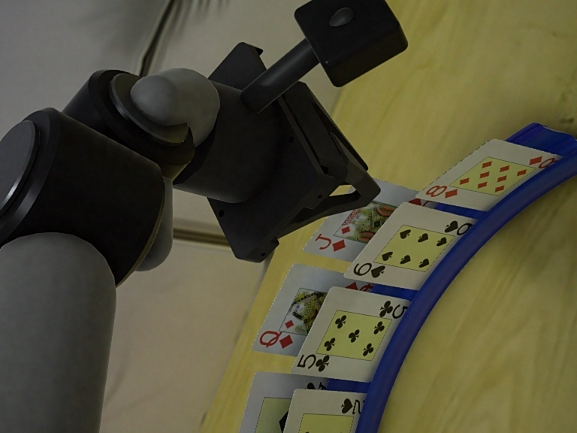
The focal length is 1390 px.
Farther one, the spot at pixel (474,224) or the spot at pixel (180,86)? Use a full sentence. Comparing the spot at pixel (474,224) with the spot at pixel (180,86), the object at greater depth is the spot at pixel (474,224).
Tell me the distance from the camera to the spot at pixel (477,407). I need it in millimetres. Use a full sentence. The camera sees the spot at pixel (477,407) at a depth of 883 mm.
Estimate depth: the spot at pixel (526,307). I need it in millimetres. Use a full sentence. The picture puts the spot at pixel (526,307) at a depth of 870 mm.
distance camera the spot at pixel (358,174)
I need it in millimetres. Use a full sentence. In this image, the depth of the spot at pixel (358,174) is roughly 737 mm.
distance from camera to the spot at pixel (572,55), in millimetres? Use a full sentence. The estimated depth of the spot at pixel (572,55) from the camera is 876 mm.
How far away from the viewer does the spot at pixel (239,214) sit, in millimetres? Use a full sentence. The distance between the camera and the spot at pixel (239,214) comes out to 705 mm.
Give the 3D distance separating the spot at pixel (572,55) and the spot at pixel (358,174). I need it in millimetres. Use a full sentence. The straight-line distance between the spot at pixel (572,55) and the spot at pixel (358,174) is 214 mm.
